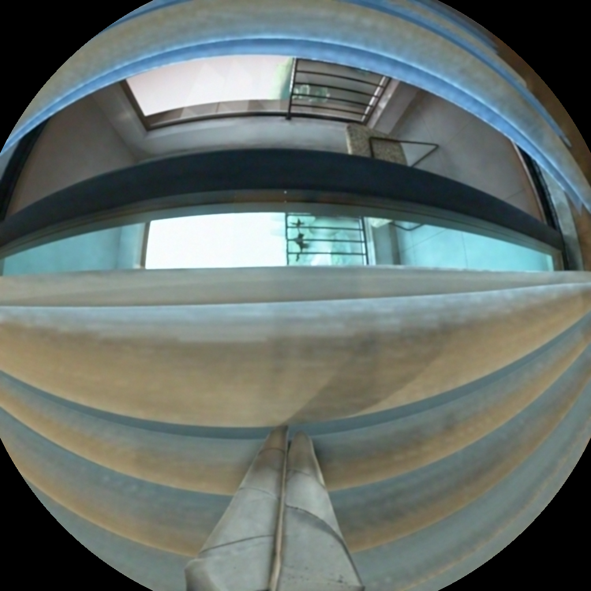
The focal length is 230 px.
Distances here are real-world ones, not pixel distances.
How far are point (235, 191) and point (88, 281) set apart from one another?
242 mm

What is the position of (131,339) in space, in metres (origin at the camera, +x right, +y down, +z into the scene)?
(-0.072, 0.019, 0.079)

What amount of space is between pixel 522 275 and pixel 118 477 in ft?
1.569

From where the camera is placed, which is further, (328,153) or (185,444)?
(328,153)

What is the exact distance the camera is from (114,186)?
280mm

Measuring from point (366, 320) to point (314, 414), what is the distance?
46 millimetres

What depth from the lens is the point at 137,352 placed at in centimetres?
7.7

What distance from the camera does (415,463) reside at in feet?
0.281

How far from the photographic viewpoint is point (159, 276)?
146 mm

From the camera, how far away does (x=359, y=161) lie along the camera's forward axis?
1.093 ft

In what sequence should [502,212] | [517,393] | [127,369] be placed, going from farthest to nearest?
[502,212], [517,393], [127,369]

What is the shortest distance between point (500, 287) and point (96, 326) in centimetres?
36.8

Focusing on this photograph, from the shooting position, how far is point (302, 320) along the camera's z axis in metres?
0.094

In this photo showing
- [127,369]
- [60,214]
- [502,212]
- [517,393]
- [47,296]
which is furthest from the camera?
[502,212]

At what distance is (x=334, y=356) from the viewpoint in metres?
0.085

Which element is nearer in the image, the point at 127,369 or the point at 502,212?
the point at 127,369

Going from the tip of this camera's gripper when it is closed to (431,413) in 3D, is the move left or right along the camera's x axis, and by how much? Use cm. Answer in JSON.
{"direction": "right", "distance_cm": 8.3}

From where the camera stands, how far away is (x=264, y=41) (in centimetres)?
17.3

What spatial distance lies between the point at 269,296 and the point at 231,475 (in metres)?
0.118

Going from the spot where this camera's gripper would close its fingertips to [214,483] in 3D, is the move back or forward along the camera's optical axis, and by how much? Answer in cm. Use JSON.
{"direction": "back", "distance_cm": 2.3}

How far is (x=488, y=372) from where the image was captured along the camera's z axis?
0.102m

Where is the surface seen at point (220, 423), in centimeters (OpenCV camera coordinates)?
(-3.3, 5.6, 8.4)

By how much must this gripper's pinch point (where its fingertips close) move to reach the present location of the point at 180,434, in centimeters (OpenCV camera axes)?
(-7.4, 2.9, 2.0)

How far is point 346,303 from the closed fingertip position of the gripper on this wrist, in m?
0.068

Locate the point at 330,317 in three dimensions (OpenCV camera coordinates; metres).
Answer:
(0.015, 0.009, 0.096)

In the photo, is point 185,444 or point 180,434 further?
point 180,434

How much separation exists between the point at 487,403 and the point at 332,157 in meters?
0.385
